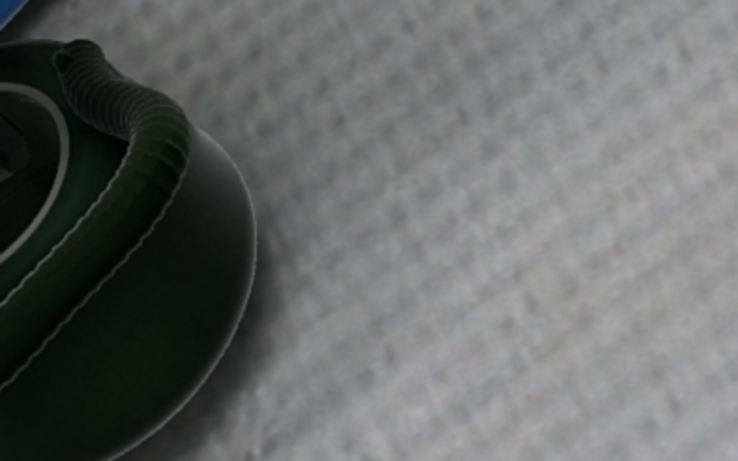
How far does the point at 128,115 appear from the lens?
3.297 ft

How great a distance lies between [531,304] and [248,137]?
10.1 centimetres

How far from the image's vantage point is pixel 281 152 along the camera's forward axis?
109.1 centimetres

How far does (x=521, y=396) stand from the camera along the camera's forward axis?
3.337 ft

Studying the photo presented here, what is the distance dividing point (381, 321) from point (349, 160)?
4.8 centimetres

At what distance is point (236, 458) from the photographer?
1.047 metres

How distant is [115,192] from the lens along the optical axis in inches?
38.69

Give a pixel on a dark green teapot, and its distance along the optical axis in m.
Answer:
(115, 207), 0.981 m

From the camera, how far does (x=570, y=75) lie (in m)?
1.062

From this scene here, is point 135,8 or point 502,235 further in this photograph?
point 135,8

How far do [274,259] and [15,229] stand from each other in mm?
69

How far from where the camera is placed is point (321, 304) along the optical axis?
1.060 meters

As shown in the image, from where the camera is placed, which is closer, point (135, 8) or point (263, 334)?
point (263, 334)

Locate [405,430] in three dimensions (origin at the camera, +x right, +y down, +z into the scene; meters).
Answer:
(0.008, 0.043, 1.028)

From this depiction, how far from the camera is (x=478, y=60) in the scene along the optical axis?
1.077 metres

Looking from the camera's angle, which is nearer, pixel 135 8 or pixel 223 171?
pixel 223 171

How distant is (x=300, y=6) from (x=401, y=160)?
0.198 ft

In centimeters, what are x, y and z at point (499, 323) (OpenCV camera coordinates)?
(2.8, 2.0, 103.1)
